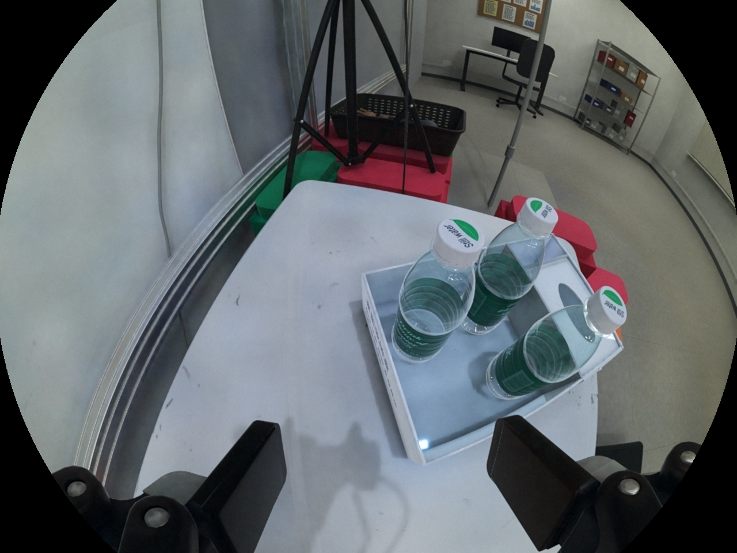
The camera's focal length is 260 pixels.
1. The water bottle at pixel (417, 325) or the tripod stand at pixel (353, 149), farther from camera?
the tripod stand
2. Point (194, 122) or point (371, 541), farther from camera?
point (194, 122)
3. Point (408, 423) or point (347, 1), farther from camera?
point (347, 1)
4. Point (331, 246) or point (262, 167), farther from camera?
point (262, 167)
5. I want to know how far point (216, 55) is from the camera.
around 0.340 m
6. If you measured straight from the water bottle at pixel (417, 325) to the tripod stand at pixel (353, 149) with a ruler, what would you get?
around 0.524 m
